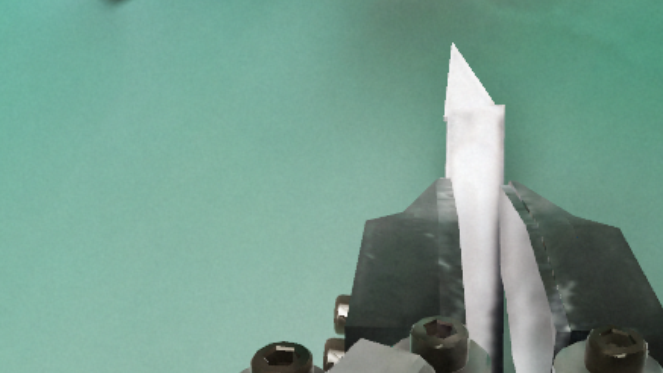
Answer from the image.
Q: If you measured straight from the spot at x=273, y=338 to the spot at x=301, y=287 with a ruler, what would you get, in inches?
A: I get 0.5 in.
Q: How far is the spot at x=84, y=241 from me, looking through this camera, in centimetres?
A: The spot at x=84, y=241 sits about 17.4 cm away.
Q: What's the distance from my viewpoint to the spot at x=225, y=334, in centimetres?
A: 16.0 cm, roughly.
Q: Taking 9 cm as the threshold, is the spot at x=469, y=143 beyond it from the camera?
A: Yes
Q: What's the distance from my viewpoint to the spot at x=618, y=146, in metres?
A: Somewhere near 0.174 m.
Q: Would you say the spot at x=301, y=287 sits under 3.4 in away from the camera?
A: No
